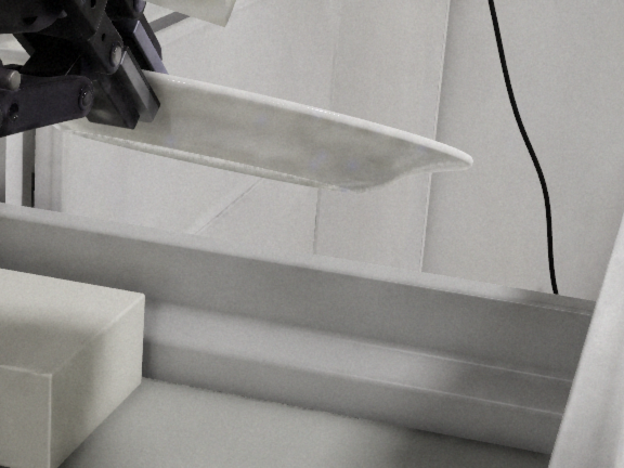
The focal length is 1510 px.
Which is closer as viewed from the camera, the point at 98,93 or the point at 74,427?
the point at 98,93

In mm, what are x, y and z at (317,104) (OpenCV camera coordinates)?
(5, -115, 1339)

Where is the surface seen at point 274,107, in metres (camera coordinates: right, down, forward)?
(-0.011, -0.039, 0.464)

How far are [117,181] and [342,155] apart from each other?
0.417 m

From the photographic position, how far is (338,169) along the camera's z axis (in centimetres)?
50.7

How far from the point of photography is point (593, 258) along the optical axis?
6.657 feet

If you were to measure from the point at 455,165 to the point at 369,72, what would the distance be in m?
1.042

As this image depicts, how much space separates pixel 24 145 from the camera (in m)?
0.825

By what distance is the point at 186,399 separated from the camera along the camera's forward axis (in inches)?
29.43

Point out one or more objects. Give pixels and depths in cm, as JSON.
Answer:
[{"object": "white plate", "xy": [280, 140], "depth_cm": 48.8}]

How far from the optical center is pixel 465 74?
6.575ft

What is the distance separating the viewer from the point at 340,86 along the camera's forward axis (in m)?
1.446

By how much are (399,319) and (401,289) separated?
0.050ft

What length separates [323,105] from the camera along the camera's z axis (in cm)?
135.9

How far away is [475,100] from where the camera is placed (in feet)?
6.596

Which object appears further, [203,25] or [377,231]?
[377,231]

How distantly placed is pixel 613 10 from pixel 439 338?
4.209 ft
